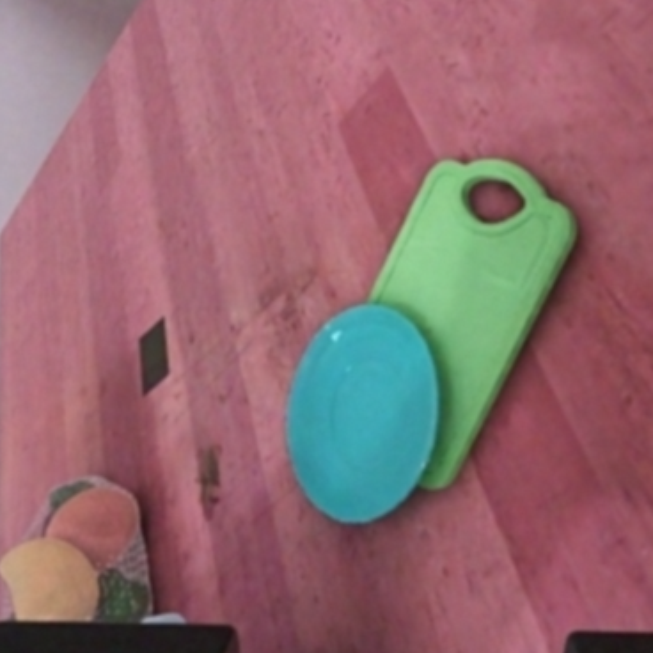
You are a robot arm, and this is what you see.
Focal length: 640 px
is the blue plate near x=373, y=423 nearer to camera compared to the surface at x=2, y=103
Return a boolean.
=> True
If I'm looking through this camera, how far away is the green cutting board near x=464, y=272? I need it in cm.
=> 27.3 cm.
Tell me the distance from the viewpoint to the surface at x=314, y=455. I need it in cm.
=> 31.9 cm.
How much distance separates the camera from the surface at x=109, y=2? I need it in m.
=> 1.630 m.
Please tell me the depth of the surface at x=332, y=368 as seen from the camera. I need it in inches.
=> 12.7 in.
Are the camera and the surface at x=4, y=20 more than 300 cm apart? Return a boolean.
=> False
